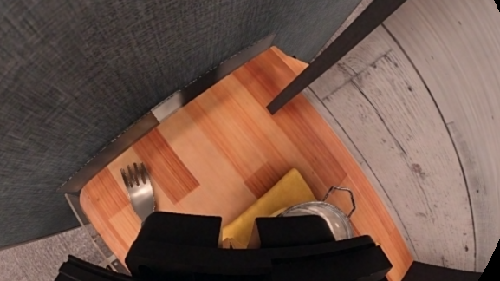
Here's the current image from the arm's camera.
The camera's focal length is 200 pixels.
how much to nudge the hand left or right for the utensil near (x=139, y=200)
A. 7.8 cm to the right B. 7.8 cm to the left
B.
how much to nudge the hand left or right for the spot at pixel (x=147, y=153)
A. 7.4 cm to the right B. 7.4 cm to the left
B.
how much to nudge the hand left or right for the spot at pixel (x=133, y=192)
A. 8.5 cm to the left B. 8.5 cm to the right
A.
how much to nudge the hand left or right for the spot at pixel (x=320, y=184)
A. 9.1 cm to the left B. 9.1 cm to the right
B.
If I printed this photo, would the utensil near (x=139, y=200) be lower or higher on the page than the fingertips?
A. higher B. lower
A.
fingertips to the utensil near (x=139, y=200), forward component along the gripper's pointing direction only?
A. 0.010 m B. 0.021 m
B.
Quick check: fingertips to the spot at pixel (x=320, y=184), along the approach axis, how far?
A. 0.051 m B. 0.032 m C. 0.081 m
A.
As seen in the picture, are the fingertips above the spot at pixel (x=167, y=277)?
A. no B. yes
B.
